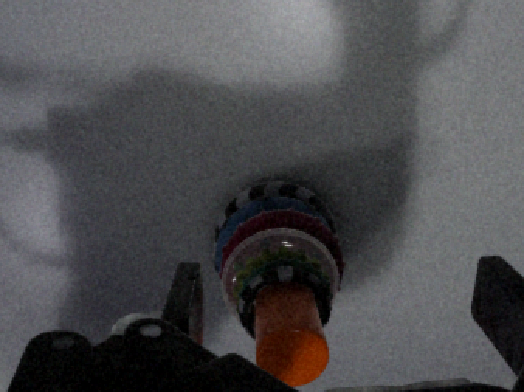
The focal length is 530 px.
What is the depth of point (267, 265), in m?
0.335
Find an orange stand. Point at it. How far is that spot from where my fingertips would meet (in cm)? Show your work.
Where the fingertips would meet: at (336, 271), depth ≈ 16.8 cm
Orange stand: at (293, 326), depth ≈ 27.3 cm
Ahead = object depth − fingertip depth = 27.3 − 16.8 = 10.5 cm
Right of the fingertips ≈ -0.6 cm
Down from the fingertips ≈ 5.0 cm
Total distance = √(ahead² + right² + down²) = √(10.5² + (-0.6)² + 5.0²) = 11.6 cm
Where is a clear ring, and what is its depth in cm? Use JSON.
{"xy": [275, 242], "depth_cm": 35.4}
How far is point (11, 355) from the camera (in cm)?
48.8
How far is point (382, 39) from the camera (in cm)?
42.2
